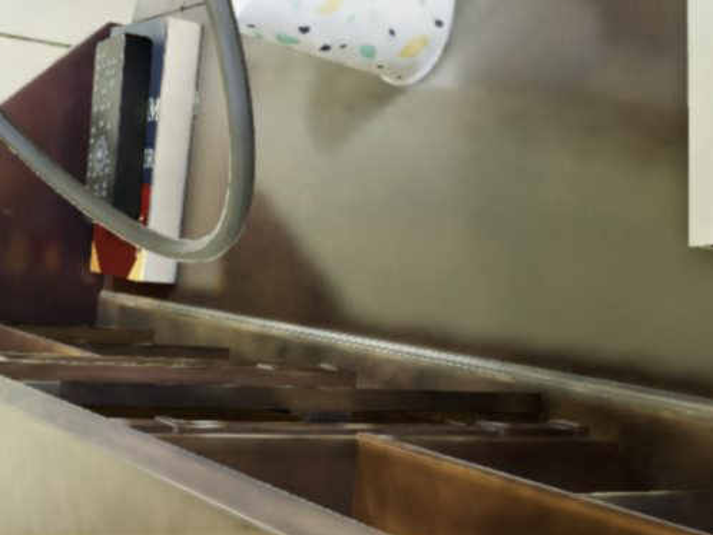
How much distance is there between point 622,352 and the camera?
53.9 cm

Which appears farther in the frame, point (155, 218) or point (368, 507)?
point (155, 218)

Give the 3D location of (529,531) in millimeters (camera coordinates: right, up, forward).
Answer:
(52, -79, 379)

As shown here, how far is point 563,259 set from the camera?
1.886 feet

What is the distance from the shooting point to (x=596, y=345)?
0.553 meters

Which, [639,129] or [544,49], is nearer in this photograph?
[639,129]

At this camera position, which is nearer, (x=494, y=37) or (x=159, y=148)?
(x=494, y=37)

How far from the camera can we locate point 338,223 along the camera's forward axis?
744mm

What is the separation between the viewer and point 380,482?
17.70 inches

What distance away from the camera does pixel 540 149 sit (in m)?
0.594

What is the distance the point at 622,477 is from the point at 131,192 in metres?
0.488

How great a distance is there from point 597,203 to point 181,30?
1.472ft

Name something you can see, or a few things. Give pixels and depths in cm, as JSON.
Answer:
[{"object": "black remote", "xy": [122, 108], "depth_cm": 90.7}, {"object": "white speckled paper cup", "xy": [404, 12], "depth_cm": 64.9}, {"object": "thick book", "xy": [161, 152], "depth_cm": 91.2}]

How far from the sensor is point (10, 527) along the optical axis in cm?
40.8

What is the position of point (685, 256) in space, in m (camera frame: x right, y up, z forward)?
(0.134, 0.004, 0.512)

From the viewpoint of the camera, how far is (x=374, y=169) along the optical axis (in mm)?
716

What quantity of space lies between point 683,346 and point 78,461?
258 millimetres

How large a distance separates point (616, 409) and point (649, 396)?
1.9 centimetres
